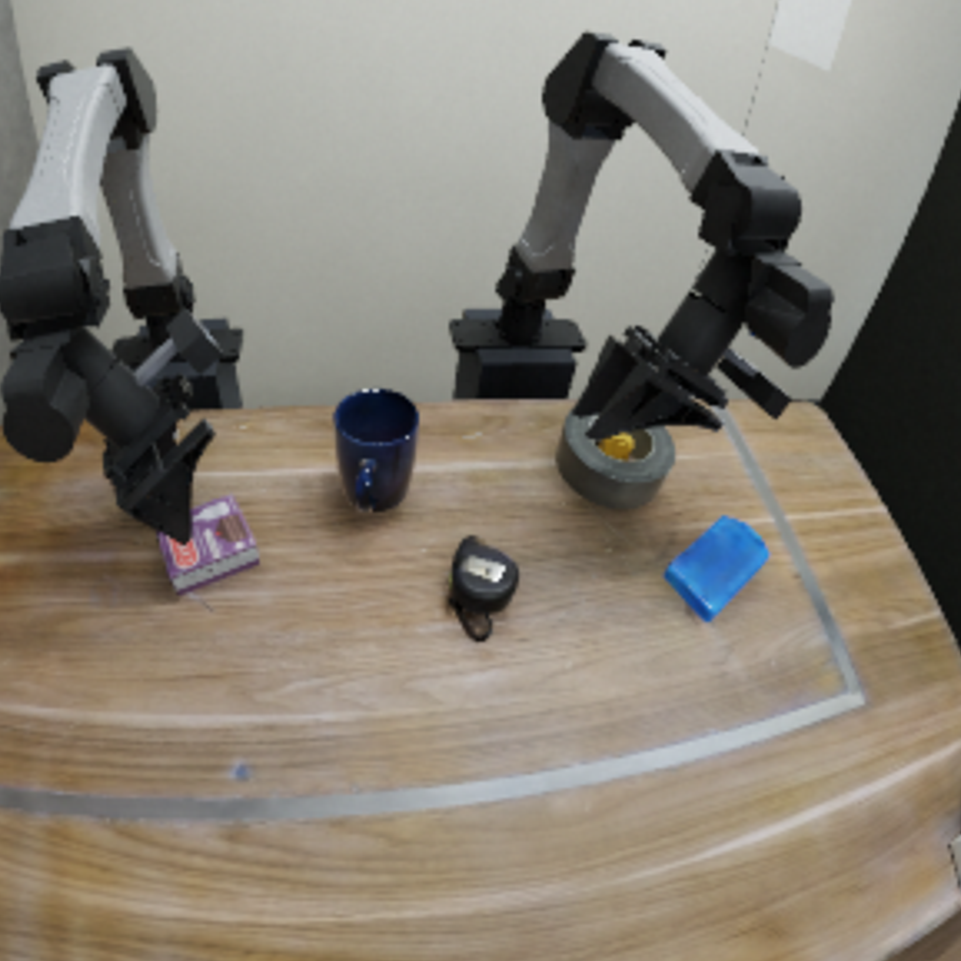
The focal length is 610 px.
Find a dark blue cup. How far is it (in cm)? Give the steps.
Pixel: (380, 480)
Edge pixels: (375, 389), (375, 511)
Apparent size = 511 - 389 = 122 px
Real size ~ 12.2 cm
Depth = focal length * real size / apparent size = 610 * 12.2 / 122 = 61.0 cm
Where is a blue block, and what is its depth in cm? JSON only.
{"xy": [716, 586], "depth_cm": 56.0}
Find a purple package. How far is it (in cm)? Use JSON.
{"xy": [227, 527], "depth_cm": 57.0}
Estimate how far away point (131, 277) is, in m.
0.658
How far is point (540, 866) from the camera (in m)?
0.405
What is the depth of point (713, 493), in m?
0.675
